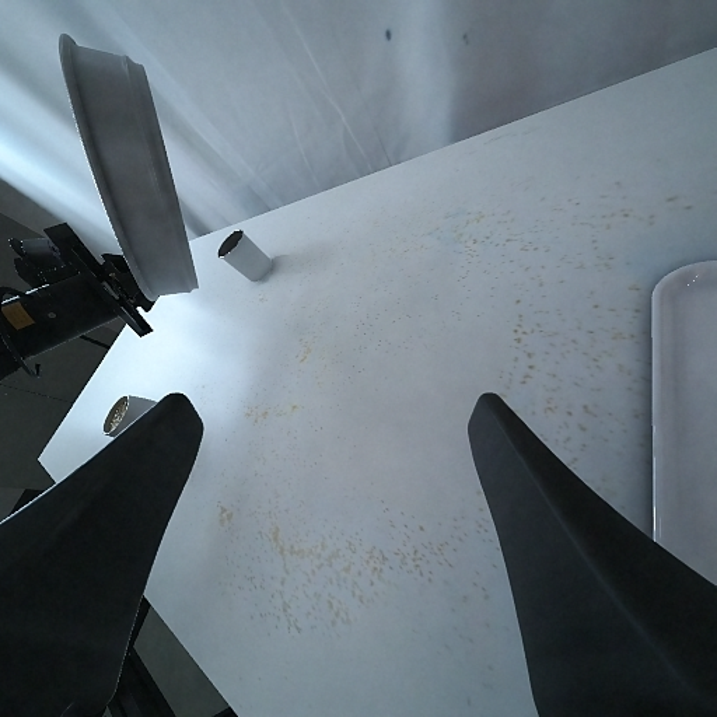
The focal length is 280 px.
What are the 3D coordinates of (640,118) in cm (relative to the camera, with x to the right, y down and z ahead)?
(30.4, -25.9, 30.7)

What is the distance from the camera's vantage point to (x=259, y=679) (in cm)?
25.2

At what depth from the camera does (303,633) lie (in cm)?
25.1

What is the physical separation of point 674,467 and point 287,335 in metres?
0.43

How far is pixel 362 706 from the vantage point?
20.9 centimetres

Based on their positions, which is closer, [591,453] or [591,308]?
[591,453]

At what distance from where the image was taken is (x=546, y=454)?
0.07 meters

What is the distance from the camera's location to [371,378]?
33.5cm

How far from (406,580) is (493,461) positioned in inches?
8.12

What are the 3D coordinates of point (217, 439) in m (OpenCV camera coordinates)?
(-0.213, 0.122, 0.431)

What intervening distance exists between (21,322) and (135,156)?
0.21 metres

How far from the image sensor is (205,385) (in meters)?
0.52

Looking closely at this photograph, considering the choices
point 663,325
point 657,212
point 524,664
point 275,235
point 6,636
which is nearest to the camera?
point 6,636

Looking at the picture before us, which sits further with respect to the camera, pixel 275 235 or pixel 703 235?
pixel 275 235

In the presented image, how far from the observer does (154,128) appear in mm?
211

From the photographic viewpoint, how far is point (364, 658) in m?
0.22

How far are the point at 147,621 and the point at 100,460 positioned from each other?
6.341 ft
